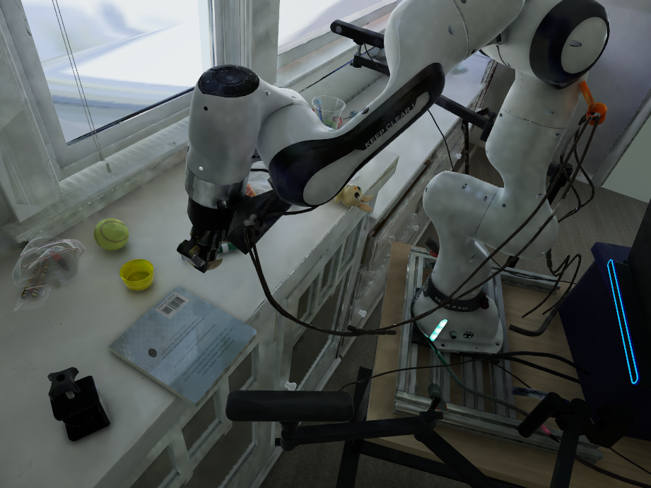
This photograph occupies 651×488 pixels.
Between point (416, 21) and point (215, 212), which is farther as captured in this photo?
point (215, 212)

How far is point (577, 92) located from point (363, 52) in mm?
1322

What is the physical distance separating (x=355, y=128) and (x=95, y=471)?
1.858ft

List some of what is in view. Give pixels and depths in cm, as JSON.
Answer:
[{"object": "yellow toy", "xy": [350, 193], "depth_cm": 104.0}, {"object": "black clamp", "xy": [88, 412], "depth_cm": 59.6}, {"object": "yellow-green ball", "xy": [108, 234], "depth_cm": 82.6}, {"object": "clear plastic bag", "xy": [32, 270], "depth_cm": 72.3}, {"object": "book", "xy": [195, 356], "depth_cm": 70.2}, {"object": "yellow cup", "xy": [133, 277], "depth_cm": 82.0}]

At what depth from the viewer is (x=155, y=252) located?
2.881 feet

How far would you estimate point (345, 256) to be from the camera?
1.365 m

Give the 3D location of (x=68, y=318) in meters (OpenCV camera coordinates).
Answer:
(-0.442, 0.129, 0.742)

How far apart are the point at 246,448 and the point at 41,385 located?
2.460 feet

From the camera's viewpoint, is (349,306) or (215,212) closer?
(215,212)

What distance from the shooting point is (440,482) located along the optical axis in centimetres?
164.2

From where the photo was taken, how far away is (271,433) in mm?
1457

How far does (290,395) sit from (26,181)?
612 millimetres

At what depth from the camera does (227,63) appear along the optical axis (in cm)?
119.7

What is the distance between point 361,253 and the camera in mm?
1508

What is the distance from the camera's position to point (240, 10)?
1112mm

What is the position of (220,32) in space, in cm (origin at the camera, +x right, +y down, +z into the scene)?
(-27.2, -54.8, 112.7)

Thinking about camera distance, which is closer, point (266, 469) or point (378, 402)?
point (378, 402)

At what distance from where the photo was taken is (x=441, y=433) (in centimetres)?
91.0
